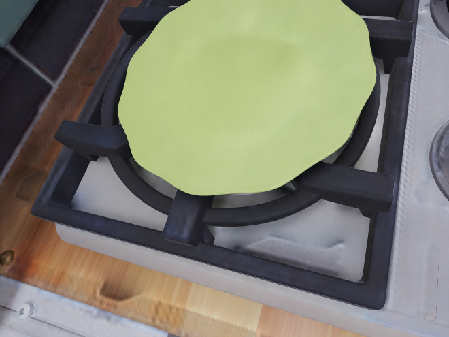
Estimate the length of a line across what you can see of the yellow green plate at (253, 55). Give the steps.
True size: about 9.4 cm
Edge pixels: (133, 156), (359, 16)
Size in pixels = sqrt((359 - 133)^2 + (156 - 16)^2) = 266 px
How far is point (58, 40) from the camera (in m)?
0.17
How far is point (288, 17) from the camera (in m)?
0.11
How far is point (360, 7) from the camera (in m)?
0.14
